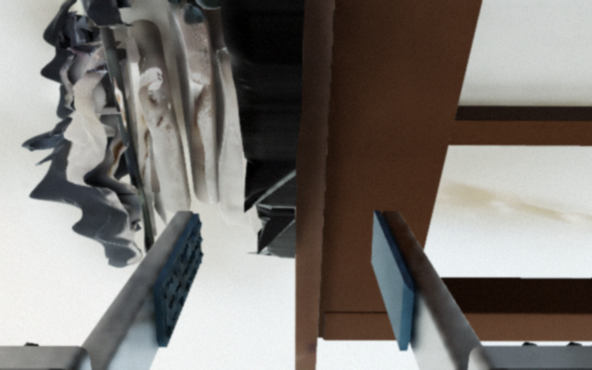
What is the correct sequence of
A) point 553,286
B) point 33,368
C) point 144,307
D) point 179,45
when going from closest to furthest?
1. point 33,368
2. point 144,307
3. point 553,286
4. point 179,45

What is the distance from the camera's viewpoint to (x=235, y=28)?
115 millimetres

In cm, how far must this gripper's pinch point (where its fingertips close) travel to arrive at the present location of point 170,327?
5.8

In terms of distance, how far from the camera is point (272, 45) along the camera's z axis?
117mm

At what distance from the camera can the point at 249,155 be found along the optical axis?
0.18 m

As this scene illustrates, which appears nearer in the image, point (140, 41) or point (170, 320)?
point (170, 320)

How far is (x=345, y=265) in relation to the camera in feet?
1.22

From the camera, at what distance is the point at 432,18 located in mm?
256

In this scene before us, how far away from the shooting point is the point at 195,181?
0.57m

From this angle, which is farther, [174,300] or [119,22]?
[119,22]

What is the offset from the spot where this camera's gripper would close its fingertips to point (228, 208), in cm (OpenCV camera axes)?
(-7.7, 0.9, 40.7)

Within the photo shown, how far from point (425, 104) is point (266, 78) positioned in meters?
0.18

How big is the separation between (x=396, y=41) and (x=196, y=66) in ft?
0.90

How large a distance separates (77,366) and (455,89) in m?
0.25

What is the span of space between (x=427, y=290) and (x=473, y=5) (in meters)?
0.18

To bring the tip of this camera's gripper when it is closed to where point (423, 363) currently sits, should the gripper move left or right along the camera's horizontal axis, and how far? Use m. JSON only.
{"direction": "right", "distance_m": 0.033}

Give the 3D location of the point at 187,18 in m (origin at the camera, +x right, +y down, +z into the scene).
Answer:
(-0.101, -0.155, 0.462)

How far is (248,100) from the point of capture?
144mm

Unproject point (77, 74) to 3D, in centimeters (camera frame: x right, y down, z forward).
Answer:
(-24.1, -12.2, 55.0)

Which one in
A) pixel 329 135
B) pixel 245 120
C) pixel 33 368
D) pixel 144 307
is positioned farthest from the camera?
pixel 329 135

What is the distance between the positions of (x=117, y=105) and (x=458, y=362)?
47.0cm

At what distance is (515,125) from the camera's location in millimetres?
643

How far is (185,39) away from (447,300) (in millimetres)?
422

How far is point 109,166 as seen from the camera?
0.53 m

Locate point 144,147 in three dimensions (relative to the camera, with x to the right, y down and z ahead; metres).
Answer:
(-0.159, -0.039, 0.525)

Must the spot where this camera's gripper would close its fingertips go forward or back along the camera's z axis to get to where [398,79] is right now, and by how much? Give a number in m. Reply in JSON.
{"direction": "forward", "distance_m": 0.099}

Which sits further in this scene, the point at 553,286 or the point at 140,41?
the point at 140,41
